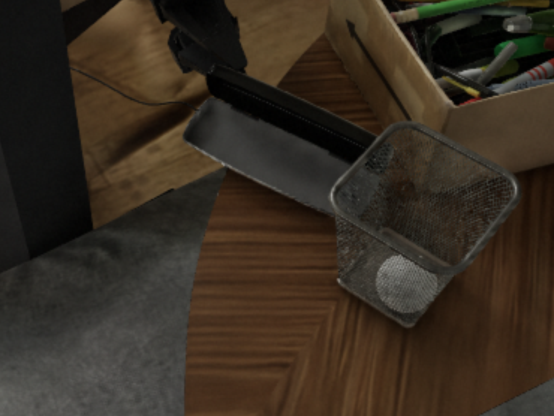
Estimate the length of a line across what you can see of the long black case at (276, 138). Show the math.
Physical size ≈ 7.3 cm
Edge pixels: (256, 182), (296, 96)
Apparent size = √((296 - 256)² + (182 - 96)²) = 95 px
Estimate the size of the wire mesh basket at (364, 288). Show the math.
Physical size ≈ 13.2 cm
Edge pixels: (350, 291), (462, 146)
Apparent size = √((462 - 350)² + (291 - 146)²) = 183 px
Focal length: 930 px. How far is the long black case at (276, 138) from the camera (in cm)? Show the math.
Distance = focal length · physical size / apparent size = 930 · 7.3 / 95 = 71.5 cm
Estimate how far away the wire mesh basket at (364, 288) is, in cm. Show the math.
Distance = focal length · physical size / apparent size = 930 · 13.2 / 183 = 67.1 cm
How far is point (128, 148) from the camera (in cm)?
201.5
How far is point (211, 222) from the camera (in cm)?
73.2
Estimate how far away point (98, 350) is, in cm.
121.0
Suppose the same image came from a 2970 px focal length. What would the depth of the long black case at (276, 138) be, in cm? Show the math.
Distance = focal length · physical size / apparent size = 2970 · 7.3 / 95 = 228.2 cm
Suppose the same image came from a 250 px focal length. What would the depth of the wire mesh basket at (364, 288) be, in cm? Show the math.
Distance = focal length · physical size / apparent size = 250 · 13.2 / 183 = 18.0 cm
